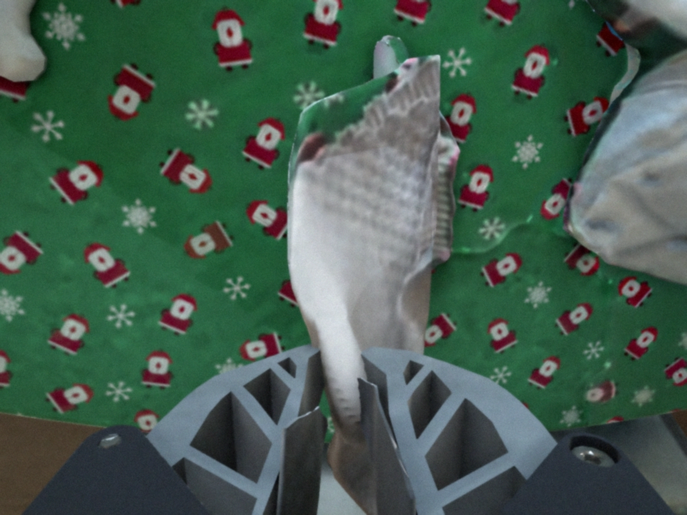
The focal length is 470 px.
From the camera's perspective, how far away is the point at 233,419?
0.279 feet

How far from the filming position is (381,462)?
0.245 feet

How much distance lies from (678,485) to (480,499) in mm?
340

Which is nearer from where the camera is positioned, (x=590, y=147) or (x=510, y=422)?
(x=510, y=422)

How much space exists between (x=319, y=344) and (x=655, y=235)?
0.196 m

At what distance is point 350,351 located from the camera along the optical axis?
0.346ft

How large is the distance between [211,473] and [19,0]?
190 millimetres

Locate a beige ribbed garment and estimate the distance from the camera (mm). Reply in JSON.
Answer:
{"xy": [357, 162], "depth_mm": 146}

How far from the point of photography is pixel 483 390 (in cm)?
8.4

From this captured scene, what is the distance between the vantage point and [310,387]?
10.8cm

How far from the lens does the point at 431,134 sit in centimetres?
16.9

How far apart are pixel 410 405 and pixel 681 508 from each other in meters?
0.322

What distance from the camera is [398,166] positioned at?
16.1 cm

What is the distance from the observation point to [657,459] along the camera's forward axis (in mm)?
322

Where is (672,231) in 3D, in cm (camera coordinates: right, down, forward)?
(15.7, -1.3, 22.5)

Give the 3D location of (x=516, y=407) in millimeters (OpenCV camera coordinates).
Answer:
(29, 25, 78)

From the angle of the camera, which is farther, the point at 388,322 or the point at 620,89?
the point at 620,89

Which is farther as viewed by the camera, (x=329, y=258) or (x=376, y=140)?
(x=376, y=140)
